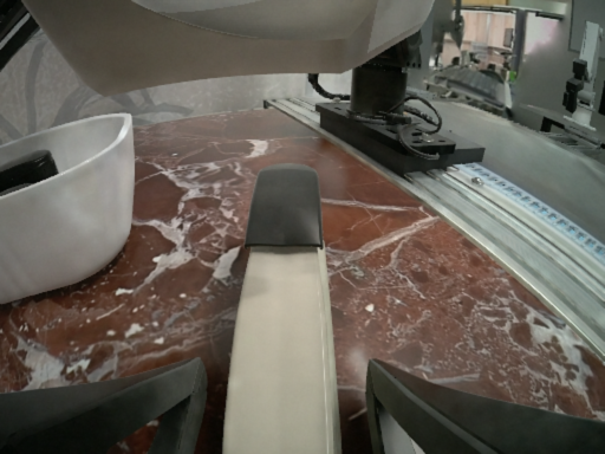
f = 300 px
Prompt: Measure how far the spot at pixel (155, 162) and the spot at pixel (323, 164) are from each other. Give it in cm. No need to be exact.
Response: Roughly 17 cm.

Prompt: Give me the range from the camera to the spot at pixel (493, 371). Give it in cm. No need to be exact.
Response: That's 10 cm.

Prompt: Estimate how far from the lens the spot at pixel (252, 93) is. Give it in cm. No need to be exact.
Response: 56 cm.

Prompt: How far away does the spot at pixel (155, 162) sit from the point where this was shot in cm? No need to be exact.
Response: Roughly 29 cm.

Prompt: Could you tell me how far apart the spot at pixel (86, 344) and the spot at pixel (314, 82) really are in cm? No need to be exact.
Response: Estimated: 38 cm.

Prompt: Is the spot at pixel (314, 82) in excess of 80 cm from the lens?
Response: no

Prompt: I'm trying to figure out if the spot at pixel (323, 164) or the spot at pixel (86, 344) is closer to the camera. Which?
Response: The closer one is the spot at pixel (86, 344).

